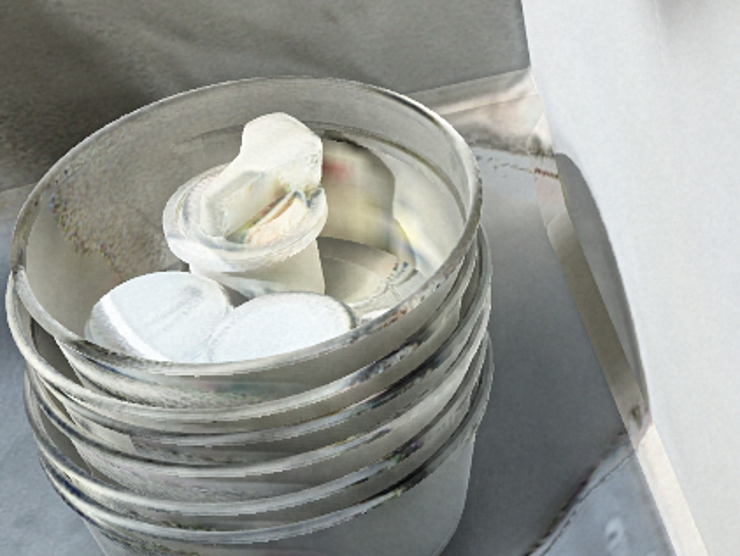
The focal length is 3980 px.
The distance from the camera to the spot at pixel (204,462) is 87.3 cm.
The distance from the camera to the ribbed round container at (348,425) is 86.8 cm.
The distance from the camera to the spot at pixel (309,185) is 91.3 cm.
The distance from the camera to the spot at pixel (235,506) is 87.1 cm.
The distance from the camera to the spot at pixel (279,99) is 93.6 cm.
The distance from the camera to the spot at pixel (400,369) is 87.1 cm.
